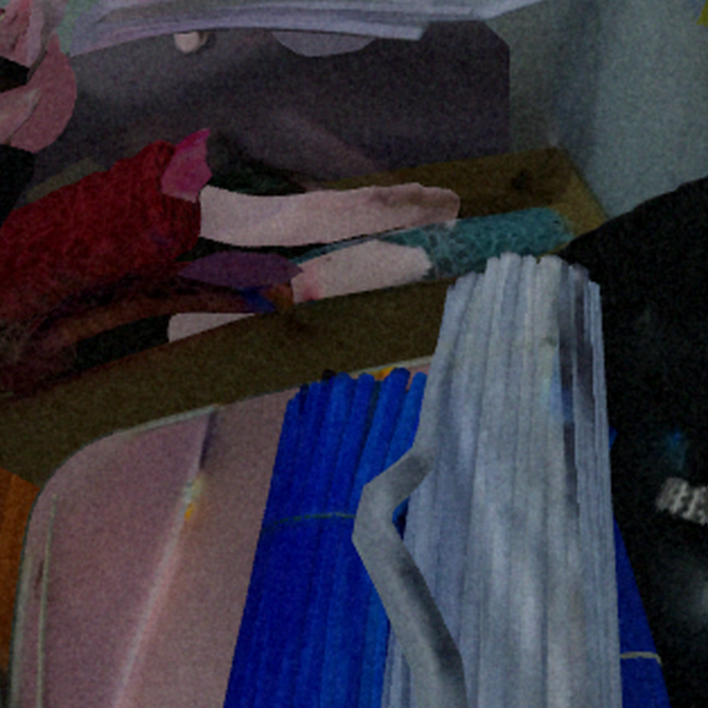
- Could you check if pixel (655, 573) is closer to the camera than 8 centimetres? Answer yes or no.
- no
